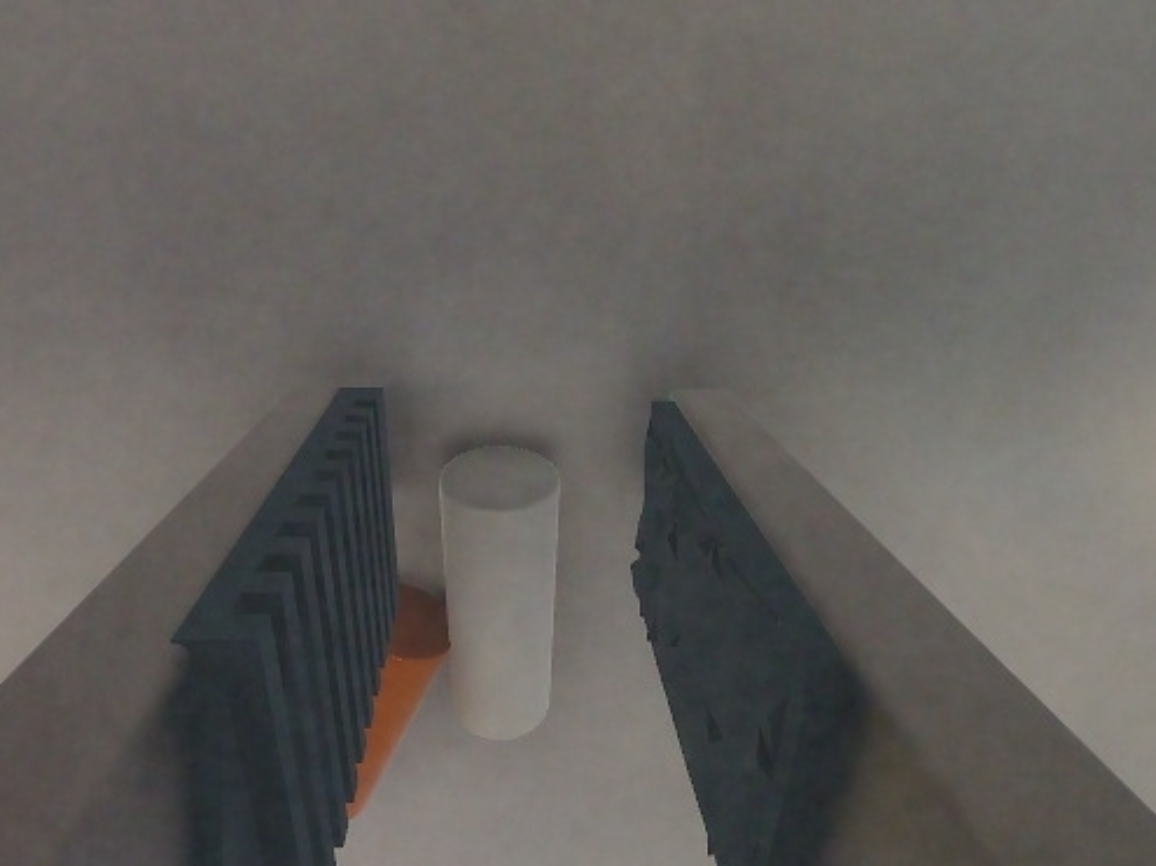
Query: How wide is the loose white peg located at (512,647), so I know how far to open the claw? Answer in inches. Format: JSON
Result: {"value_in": 0.5}
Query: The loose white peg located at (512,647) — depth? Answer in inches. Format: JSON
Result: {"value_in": 3.7}
